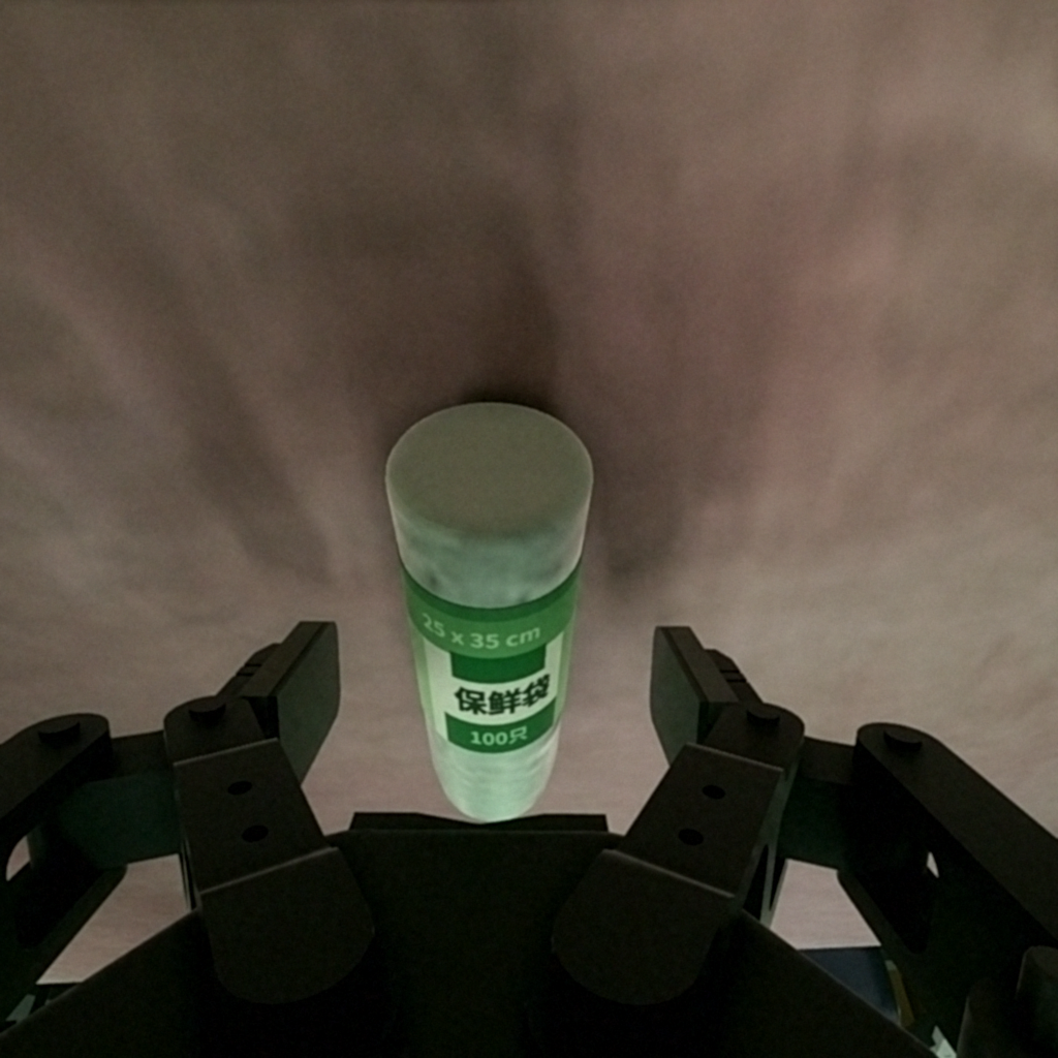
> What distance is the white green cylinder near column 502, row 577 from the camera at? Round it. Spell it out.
Eleven centimetres.
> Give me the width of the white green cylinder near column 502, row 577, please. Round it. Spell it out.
Three centimetres.
